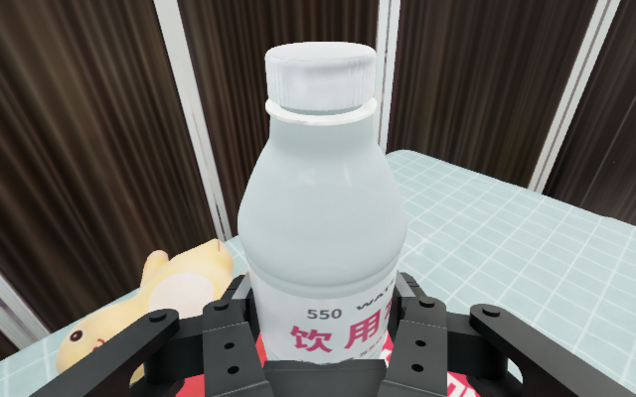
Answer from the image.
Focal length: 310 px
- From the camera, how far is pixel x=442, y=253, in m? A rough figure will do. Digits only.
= 0.54
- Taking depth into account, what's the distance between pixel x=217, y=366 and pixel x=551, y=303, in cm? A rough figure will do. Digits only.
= 54
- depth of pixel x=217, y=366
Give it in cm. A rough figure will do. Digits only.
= 7
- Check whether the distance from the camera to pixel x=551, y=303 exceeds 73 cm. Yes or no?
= No
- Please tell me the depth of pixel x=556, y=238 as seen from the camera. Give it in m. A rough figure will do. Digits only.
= 0.56
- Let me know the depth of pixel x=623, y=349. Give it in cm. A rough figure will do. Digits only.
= 39
